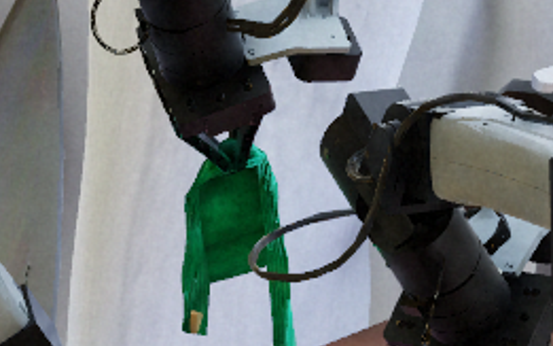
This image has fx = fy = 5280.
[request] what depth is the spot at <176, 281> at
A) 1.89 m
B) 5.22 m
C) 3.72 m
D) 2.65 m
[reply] C)
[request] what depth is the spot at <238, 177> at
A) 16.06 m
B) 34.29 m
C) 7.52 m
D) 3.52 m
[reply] D)
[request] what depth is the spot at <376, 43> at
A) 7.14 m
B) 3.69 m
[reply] B)
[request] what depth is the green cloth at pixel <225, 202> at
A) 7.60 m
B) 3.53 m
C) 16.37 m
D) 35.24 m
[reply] B)
